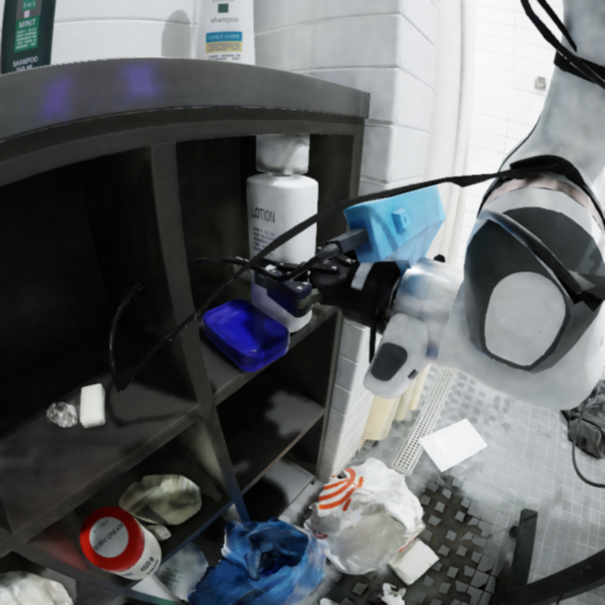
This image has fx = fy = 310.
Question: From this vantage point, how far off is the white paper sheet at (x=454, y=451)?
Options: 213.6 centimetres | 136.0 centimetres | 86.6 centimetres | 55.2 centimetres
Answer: 86.6 centimetres

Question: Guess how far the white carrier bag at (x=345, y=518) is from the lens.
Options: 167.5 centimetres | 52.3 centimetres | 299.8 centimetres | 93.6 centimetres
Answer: 52.3 centimetres

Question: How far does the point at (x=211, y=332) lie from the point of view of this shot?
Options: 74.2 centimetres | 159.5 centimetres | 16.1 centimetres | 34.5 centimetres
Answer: 34.5 centimetres

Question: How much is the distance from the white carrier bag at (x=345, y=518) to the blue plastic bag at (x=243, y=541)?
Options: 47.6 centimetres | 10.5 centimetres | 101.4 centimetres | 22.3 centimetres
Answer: 22.3 centimetres

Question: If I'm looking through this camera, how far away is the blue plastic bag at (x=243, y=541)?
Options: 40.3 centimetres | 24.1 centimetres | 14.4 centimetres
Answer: 40.3 centimetres

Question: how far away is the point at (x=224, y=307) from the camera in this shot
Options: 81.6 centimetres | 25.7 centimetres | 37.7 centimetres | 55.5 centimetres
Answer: 37.7 centimetres

